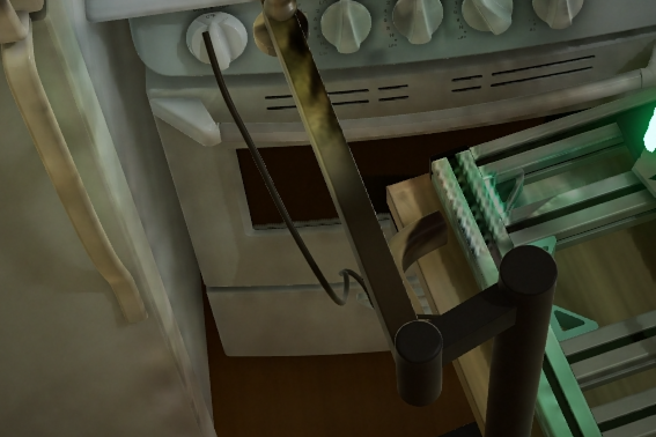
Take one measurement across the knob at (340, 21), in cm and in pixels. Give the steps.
Actual span ≈ 5.1 cm
Edge pixels: (324, 11), (365, 38)
Apparent span = √((365 - 324)² + (38 - 11)²) = 49 px
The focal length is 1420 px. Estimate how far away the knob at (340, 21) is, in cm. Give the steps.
Depth = focal length × actual span / apparent span = 1420 × 5.1 / 49 = 147.8 cm
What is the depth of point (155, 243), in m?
1.690
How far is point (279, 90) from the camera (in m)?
1.510
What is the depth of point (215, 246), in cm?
182.3
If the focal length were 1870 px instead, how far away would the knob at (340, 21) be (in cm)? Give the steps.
Depth = focal length × actual span / apparent span = 1870 × 5.1 / 49 = 194.6 cm
